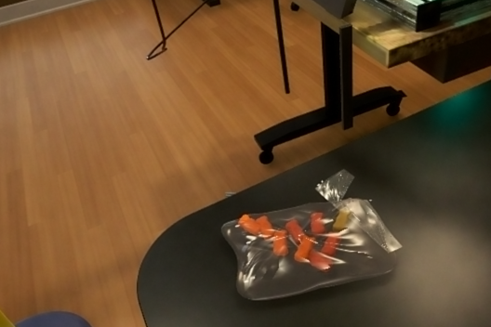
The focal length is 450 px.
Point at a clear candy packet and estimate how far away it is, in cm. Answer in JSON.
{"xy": [294, 268], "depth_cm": 38.0}
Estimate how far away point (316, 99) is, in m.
1.849
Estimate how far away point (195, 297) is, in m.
0.389
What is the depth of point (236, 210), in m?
0.464
